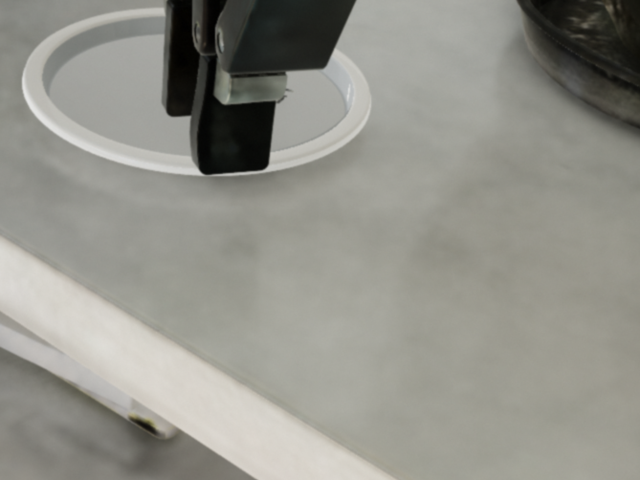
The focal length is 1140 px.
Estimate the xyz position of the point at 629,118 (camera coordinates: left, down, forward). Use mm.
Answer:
(-115, -45, 419)

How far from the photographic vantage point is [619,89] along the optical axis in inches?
16.24

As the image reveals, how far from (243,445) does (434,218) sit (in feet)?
0.334

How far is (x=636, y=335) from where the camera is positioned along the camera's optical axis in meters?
0.317

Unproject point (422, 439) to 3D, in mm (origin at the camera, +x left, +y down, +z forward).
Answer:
(-25, 48, 274)

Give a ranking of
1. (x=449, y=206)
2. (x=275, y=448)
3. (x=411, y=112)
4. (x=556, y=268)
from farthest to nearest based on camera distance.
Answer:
(x=411, y=112)
(x=449, y=206)
(x=556, y=268)
(x=275, y=448)

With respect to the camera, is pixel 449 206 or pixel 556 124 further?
pixel 556 124

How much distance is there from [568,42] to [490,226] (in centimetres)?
10.2

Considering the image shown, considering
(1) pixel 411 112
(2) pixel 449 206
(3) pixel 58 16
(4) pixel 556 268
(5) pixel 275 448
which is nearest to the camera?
(5) pixel 275 448

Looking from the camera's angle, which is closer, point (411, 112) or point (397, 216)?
point (397, 216)

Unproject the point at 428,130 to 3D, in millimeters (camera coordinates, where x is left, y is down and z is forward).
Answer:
(-38, -39, 402)

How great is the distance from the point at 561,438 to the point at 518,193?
11.4cm

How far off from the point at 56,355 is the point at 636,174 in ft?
0.979

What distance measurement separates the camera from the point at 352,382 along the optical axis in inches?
11.34

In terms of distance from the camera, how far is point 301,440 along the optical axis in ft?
0.915

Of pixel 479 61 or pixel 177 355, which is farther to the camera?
pixel 479 61

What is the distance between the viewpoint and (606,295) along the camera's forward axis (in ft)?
1.087

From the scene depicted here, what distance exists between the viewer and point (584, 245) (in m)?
0.352

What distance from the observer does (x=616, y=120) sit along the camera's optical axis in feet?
1.394

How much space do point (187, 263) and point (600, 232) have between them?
132 millimetres

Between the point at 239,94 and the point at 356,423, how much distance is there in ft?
0.311

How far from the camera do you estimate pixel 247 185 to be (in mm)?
359

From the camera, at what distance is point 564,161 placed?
0.395 metres
